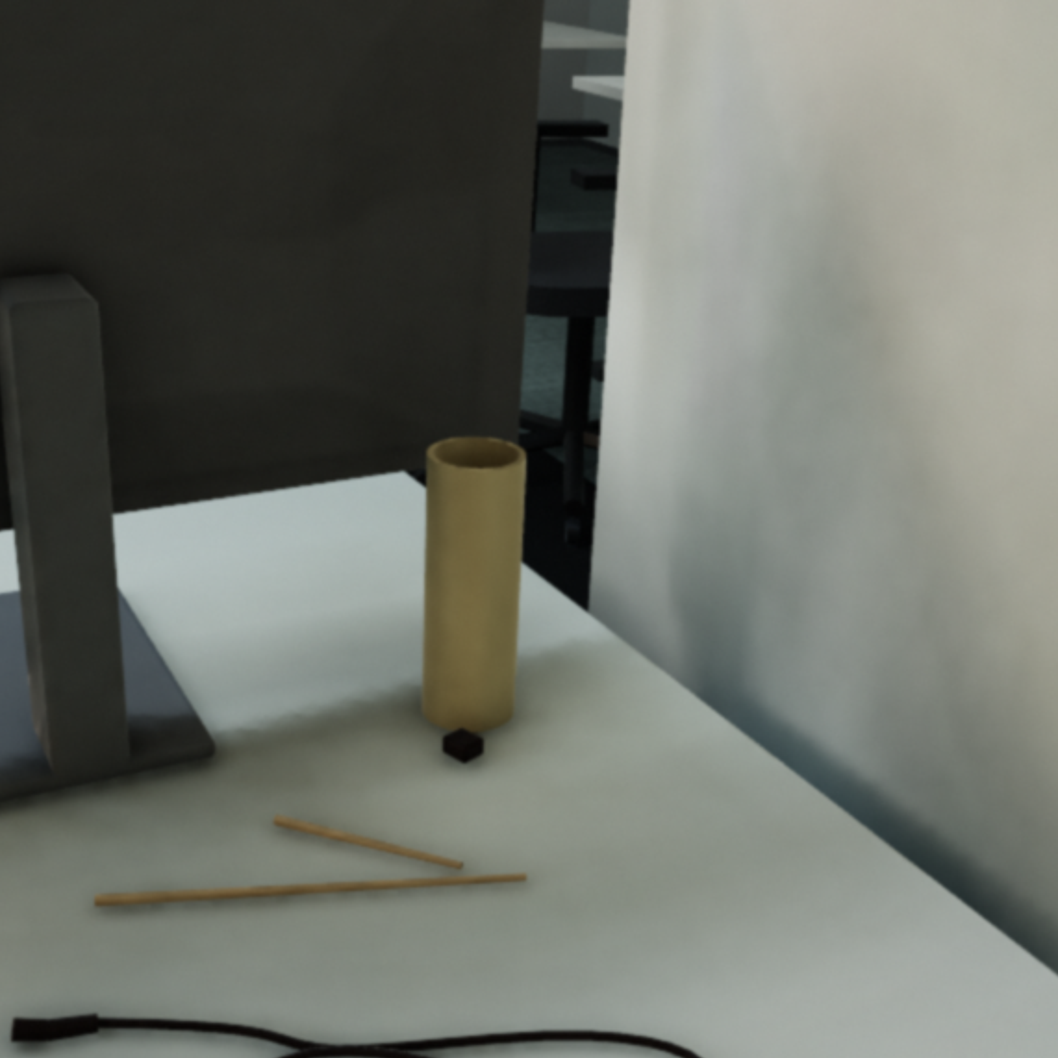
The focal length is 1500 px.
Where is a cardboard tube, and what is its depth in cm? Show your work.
Pixel: (477, 510)
Opposite edges: (424, 583), (520, 585)
Size in the image = sqrt((520 - 424)**2 + (585 - 583)**2) = 96 px
Real size ~ 4.5 cm
Distance from the camera = focal length * real size / size in the image = 1500 * 4.5 / 96 = 70.3 cm
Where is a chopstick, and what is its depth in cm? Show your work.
Pixel: (108, 897)
Opposite edges: (94, 900), (525, 878)
Size in the image = sqrt((525 - 94)**2 + (900 - 878)**2) = 432 px
Real size ~ 17.2 cm
Distance from the camera = focal length * real size / size in the image = 1500 * 17.2 / 432 = 59.7 cm
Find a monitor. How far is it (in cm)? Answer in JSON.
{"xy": [219, 221], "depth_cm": 65.6}
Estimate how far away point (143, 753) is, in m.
0.680
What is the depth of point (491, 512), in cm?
68.4
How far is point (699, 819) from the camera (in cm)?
66.9
